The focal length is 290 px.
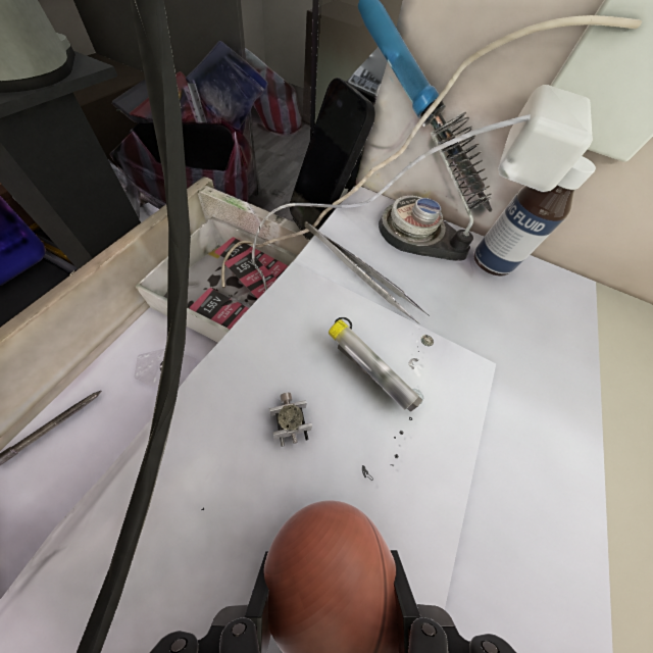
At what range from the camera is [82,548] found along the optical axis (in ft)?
0.52

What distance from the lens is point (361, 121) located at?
298mm

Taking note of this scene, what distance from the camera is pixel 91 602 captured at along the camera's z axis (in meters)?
0.15

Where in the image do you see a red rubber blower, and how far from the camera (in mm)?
[336, 595], 109 mm

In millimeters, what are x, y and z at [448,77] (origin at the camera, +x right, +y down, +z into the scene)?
(108, -220, 254)

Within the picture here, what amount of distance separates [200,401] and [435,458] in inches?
6.75

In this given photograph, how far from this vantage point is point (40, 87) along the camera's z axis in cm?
38.2

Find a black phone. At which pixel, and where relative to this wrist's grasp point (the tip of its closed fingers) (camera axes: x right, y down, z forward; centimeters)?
[341, 106], offset (1.4, -36.5, 17.1)

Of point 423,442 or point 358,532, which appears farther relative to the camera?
point 423,442

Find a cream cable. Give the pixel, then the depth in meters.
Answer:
(615,22), 0.182 meters

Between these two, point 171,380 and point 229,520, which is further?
point 229,520

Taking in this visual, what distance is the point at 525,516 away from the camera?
7.62 inches

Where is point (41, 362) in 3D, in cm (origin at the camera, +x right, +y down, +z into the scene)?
(-33.6, 4.3, 34.0)

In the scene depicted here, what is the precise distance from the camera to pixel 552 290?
0.31m

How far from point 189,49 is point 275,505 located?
5.476ft

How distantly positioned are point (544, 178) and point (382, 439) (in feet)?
0.71

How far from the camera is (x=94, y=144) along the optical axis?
0.51 m

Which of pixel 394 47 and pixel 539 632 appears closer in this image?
pixel 539 632

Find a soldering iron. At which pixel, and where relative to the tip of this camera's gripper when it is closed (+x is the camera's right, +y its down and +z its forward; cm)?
(377,22), offset (4.0, -37.8, 9.6)

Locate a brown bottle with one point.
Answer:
(495, 256)

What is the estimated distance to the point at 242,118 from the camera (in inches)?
44.21

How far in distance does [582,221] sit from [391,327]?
0.23 metres

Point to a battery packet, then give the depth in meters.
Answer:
(239, 267), 0.424 meters
